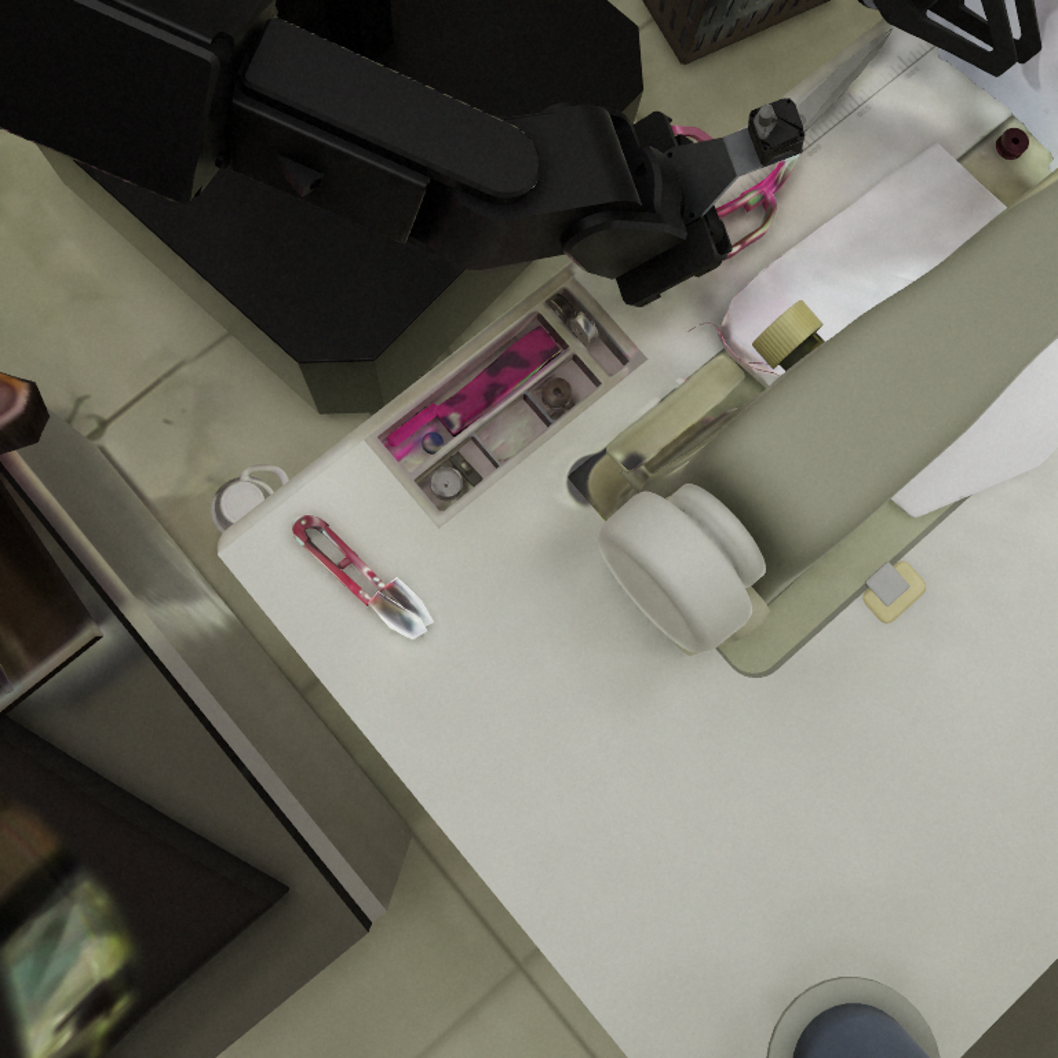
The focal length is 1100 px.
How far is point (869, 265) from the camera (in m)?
0.773
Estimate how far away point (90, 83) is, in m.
0.507
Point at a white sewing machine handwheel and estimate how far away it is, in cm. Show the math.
Pixel: (695, 595)
Edges: (630, 498), (743, 624)
Size in pixels = √((743 − 630)² + (624 − 498)²) = 169 px
Actual size ≈ 8.2 cm
Depth = focal length × actual size ÷ size in pixels = 1100 × 8.2 ÷ 169 = 53.4 cm
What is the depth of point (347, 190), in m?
0.570
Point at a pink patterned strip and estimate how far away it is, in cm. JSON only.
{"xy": [500, 385], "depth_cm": 75.0}
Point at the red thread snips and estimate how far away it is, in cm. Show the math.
Pixel: (397, 617)
Edges: (299, 516), (426, 632)
Size in pixels = √((426 − 299)² + (632 − 516)²) = 172 px
Actual size ≈ 11.0 cm
Depth = focal length × actual size ÷ size in pixels = 1100 × 11.0 ÷ 172 = 70.3 cm
